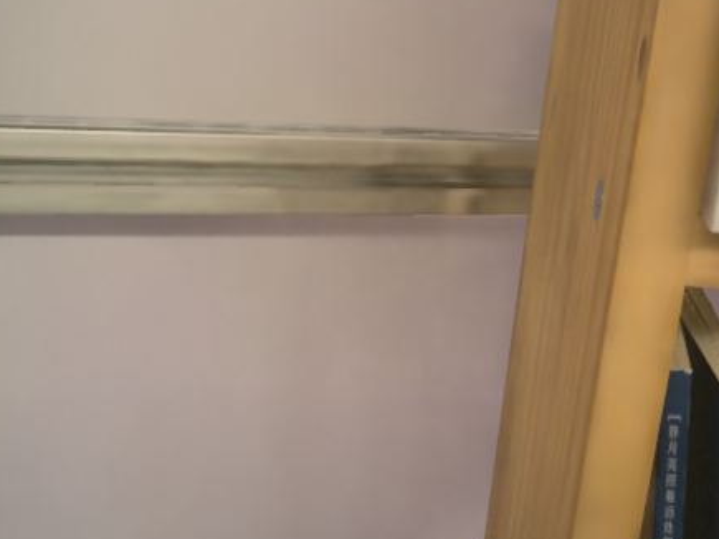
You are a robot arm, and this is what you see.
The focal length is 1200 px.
- the wooden shelf located at column 584, row 510 z-depth: 24 centimetres
- depth to point column 68, row 95: 43 centimetres
- range offset point column 141, row 440 behind point column 620, row 65: 24 centimetres
- range to point column 58, row 458: 47 centimetres
